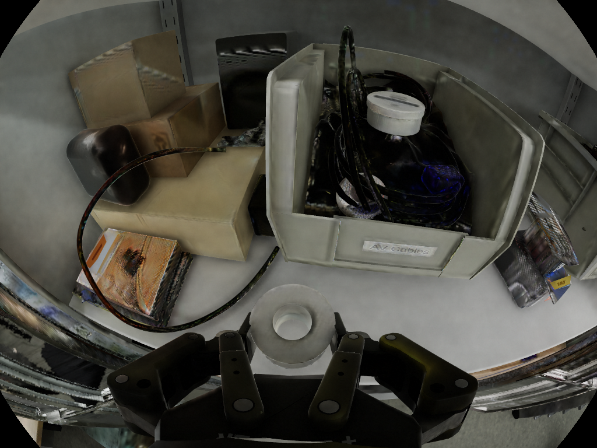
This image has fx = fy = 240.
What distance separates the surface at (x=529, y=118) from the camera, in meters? approximately 0.310 m
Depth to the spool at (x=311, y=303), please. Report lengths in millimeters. approximately 139 mm
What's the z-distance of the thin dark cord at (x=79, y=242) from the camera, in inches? approximately 5.2 in
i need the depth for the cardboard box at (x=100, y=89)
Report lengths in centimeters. approximately 16.4 cm
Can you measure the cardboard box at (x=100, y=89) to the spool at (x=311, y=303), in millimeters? approximately 301 mm
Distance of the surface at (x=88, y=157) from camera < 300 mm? yes
